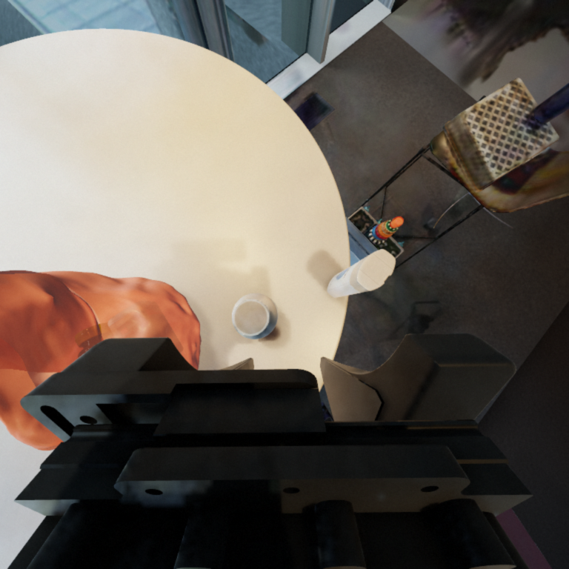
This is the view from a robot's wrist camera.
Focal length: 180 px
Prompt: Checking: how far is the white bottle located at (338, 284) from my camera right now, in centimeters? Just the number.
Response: 22.9

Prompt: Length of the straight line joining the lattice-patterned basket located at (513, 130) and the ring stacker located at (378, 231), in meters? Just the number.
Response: 0.552

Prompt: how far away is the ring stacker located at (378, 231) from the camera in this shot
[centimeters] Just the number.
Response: 94.3

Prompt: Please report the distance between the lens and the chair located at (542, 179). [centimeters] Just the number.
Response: 69.1

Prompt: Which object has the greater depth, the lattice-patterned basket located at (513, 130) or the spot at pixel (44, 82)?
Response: lattice-patterned basket located at (513, 130)

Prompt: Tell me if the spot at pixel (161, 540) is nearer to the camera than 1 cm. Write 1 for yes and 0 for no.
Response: 0

